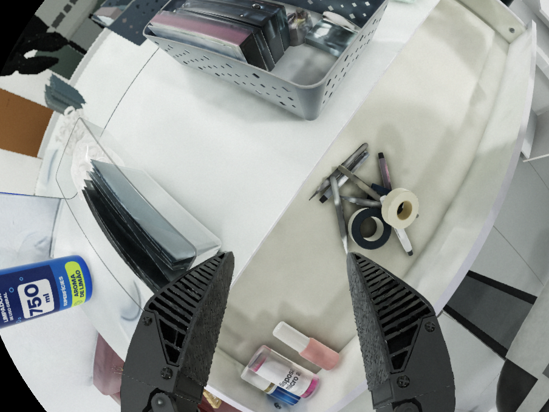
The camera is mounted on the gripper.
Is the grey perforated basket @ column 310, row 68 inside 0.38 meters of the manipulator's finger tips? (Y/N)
Y.

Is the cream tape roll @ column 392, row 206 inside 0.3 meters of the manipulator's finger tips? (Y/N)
Y.

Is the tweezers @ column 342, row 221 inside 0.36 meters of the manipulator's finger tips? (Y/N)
Y.

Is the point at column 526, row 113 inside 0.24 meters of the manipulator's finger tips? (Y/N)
N.

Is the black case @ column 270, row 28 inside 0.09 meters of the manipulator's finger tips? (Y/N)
N.

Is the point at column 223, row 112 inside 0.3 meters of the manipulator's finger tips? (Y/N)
Y.

